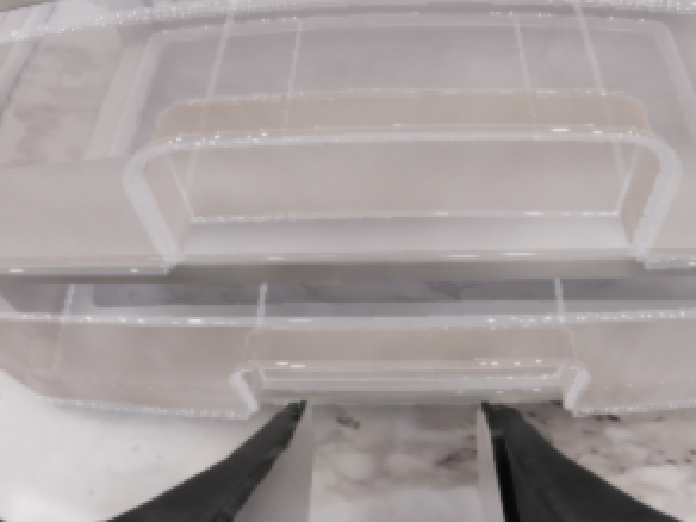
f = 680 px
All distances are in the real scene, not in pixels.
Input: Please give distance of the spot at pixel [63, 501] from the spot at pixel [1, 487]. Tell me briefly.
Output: Somewhere around 2.3 centimeters.
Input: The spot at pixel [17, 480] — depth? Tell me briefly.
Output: 17.7 centimeters or so.
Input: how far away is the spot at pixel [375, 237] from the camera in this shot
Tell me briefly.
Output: Roughly 11.9 centimeters from the viewpoint.
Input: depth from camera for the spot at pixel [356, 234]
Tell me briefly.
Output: 12.0 centimeters.
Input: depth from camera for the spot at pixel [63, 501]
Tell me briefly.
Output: About 17.3 centimeters from the camera.
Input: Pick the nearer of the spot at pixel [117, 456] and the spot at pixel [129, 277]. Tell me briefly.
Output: That's the spot at pixel [129, 277].
